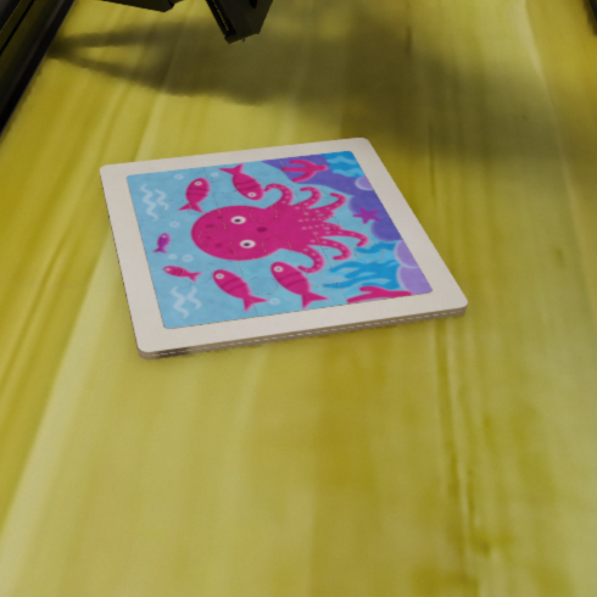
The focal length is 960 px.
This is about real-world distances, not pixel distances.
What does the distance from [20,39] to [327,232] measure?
0.620ft

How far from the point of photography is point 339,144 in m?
0.399

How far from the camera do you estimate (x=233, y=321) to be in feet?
1.020

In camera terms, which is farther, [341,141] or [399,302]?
[341,141]

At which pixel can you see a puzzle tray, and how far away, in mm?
(129,238), 343 mm

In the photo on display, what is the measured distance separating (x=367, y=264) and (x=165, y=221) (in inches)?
3.00

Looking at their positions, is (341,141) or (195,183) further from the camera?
(341,141)

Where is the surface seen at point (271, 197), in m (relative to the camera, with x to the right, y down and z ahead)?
(-0.011, -0.038, 0.366)

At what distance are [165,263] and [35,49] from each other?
0.579 ft

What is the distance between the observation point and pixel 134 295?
31.8 cm

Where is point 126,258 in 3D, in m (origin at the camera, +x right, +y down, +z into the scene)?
(-0.060, -0.014, 0.333)

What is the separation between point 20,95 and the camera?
1.378 feet

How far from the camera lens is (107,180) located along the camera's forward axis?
370 mm

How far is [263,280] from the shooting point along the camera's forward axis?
0.328 meters

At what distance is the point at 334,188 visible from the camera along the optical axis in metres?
0.373

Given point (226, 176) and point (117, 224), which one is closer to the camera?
point (117, 224)

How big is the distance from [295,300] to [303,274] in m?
0.014

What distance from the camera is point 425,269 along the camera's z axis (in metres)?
0.337
